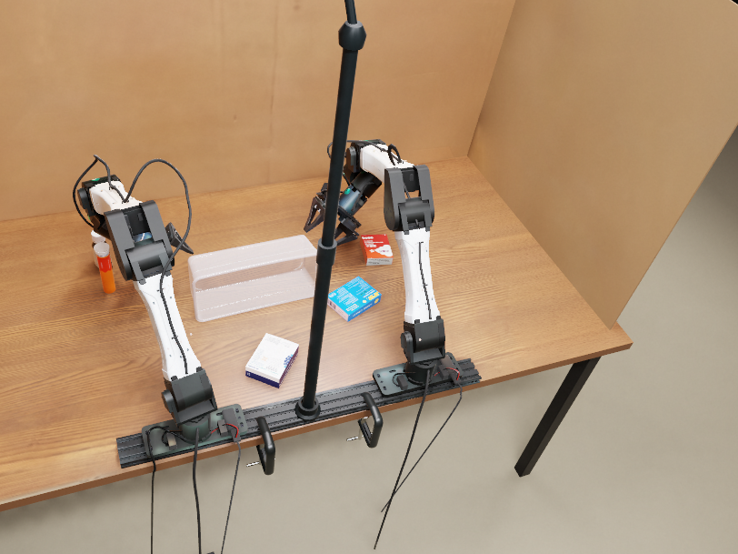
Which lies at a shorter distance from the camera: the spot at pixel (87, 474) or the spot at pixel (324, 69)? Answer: The spot at pixel (87, 474)
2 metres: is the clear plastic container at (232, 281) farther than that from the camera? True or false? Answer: False
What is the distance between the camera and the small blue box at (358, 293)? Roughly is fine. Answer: 1.7 metres
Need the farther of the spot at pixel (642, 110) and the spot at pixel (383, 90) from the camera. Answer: The spot at pixel (383, 90)
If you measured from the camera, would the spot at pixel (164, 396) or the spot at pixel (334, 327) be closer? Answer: The spot at pixel (164, 396)
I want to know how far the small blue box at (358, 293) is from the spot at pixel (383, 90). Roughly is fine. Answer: 0.6 metres
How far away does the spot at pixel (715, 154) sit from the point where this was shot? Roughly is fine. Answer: 1.4 metres
